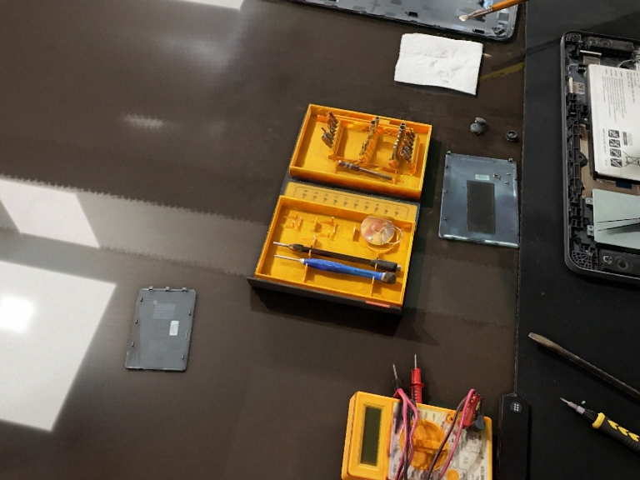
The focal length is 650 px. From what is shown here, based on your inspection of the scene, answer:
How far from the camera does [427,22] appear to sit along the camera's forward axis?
0.891m

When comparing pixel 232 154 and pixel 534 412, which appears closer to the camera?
pixel 534 412

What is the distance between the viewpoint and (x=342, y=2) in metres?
0.911

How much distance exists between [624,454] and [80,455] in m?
0.467

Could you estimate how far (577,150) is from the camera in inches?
29.40

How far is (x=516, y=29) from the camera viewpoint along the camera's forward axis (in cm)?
89.1

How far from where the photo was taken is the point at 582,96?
31.64 inches

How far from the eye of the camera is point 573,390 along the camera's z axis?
597 mm

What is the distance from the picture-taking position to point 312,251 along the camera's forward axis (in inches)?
26.04

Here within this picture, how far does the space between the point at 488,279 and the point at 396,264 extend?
98 millimetres

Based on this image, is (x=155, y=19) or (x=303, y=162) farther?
(x=155, y=19)

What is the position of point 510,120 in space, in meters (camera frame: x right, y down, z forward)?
(0.231, -0.145, 0.794)

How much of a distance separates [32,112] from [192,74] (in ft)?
0.639

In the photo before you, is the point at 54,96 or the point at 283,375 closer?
the point at 283,375

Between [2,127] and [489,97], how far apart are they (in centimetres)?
58.7

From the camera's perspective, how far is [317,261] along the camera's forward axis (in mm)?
651

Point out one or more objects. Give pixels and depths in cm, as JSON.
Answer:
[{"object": "black flexible extension shaft", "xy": [383, 266], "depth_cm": 65.3}, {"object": "white paper towel", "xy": [427, 57], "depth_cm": 84.7}, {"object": "small grey cover panel", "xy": [169, 334], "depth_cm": 62.0}, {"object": "orange handled brush", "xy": [474, 14], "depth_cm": 80.5}, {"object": "blue precision screwdriver", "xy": [342, 270], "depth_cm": 64.8}, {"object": "grey laptop cover panel", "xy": [467, 214], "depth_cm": 70.8}]

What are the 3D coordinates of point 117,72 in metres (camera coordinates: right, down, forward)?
(-0.256, -0.211, 0.824)
